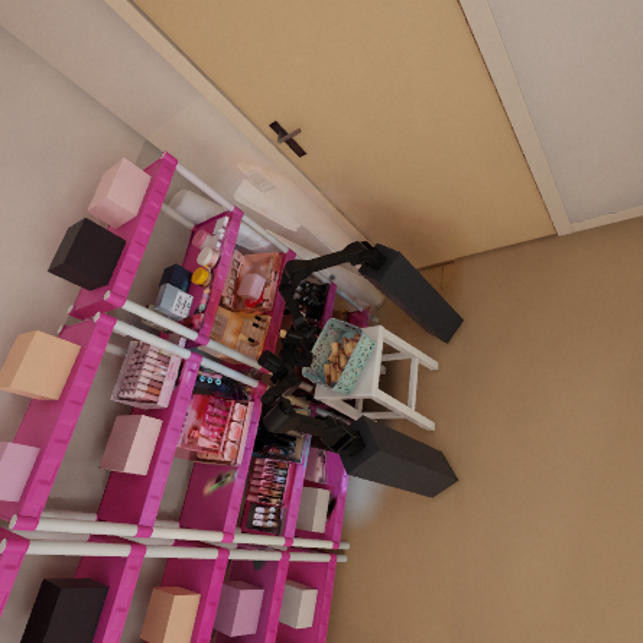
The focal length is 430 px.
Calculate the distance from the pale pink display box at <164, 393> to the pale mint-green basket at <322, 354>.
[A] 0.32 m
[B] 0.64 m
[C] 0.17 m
B
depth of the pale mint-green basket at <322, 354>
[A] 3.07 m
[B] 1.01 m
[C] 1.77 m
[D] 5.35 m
C
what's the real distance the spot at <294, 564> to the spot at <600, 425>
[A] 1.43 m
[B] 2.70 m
A
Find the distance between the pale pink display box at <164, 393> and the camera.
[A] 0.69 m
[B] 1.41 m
B
